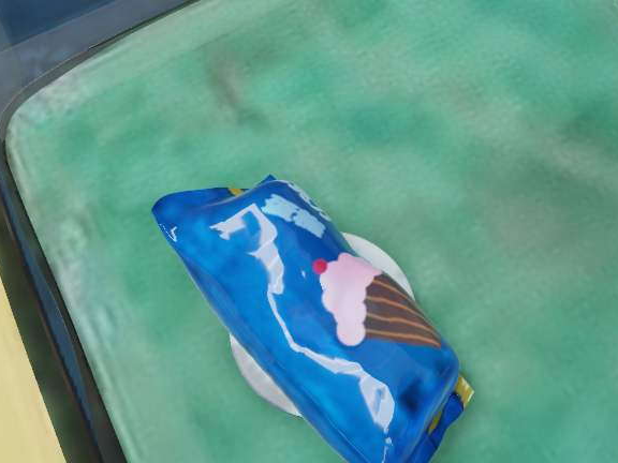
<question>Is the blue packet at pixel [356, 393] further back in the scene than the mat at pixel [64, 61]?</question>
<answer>No</answer>
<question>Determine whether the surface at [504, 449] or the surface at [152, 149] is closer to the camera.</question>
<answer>The surface at [504, 449]</answer>
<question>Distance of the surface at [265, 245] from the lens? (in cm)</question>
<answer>Approx. 15.1 cm</answer>
